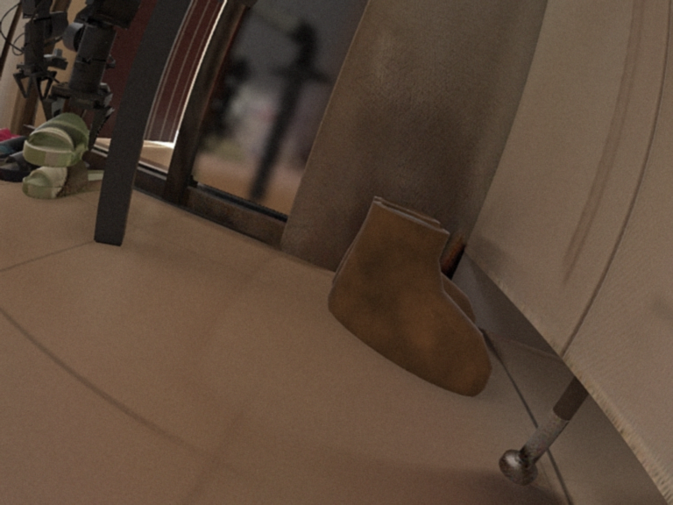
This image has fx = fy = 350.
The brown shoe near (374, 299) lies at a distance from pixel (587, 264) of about 24 cm.
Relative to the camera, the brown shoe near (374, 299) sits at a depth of 41 cm.
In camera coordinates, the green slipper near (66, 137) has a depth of 36 cm.
